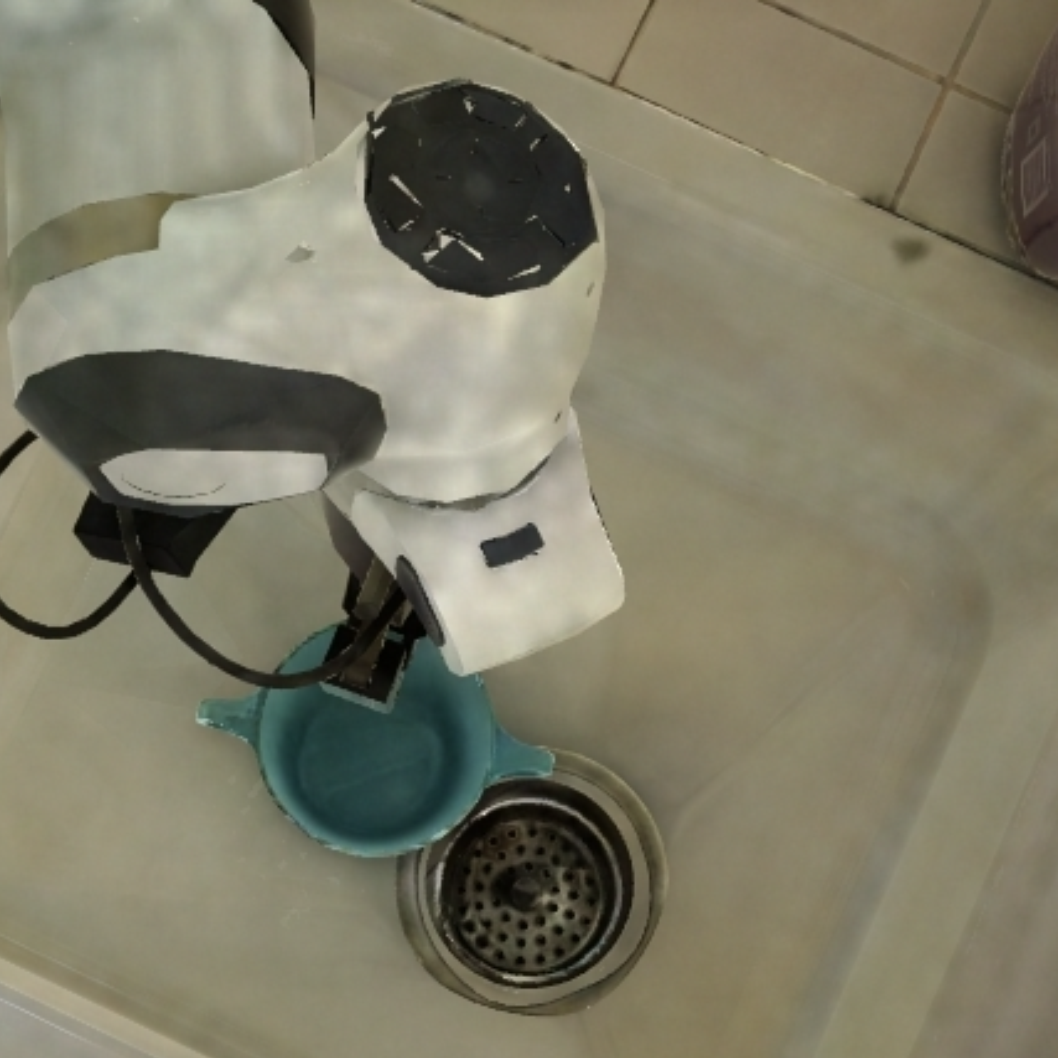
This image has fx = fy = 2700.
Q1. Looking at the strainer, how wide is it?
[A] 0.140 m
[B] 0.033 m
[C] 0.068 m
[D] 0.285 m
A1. [C] 0.068 m

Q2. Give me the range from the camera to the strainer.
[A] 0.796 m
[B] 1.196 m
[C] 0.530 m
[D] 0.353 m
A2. [B] 1.196 m

